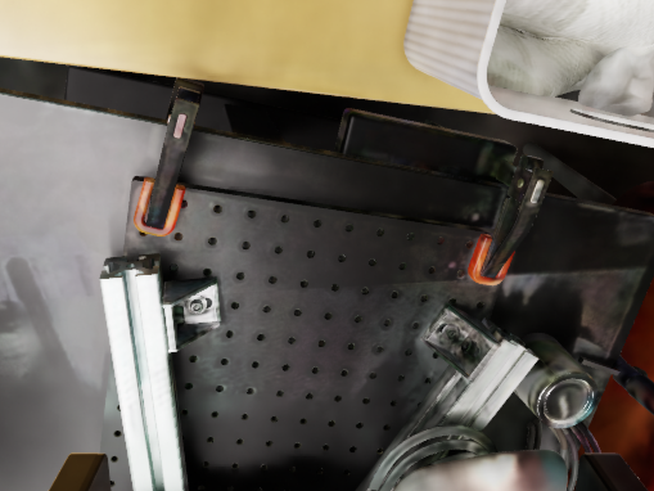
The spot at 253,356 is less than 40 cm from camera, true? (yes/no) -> no
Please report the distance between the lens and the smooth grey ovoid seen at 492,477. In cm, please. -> Estimated at 52.1 cm.
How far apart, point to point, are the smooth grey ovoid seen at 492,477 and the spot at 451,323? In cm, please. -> ~12.4 cm
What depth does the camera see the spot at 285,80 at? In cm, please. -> Around 48.5 cm.
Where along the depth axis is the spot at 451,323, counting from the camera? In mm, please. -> About 550 mm from the camera.
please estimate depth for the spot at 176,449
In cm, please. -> Maybe 50.2 cm.
